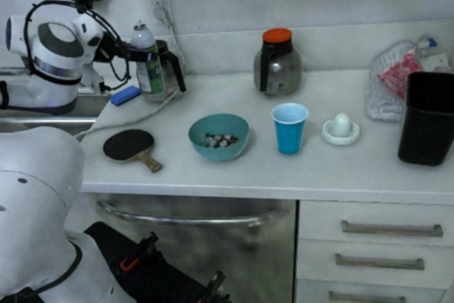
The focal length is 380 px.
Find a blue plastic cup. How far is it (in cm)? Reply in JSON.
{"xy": [289, 125], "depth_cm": 95.2}
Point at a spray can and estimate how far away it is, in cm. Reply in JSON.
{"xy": [150, 75], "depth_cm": 101.7}
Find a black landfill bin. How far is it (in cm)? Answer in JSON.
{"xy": [433, 118], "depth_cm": 83.0}
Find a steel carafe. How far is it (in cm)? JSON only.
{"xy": [276, 77], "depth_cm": 120.2}
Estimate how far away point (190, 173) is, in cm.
103.0
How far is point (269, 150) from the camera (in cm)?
106.0
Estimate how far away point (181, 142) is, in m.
1.140
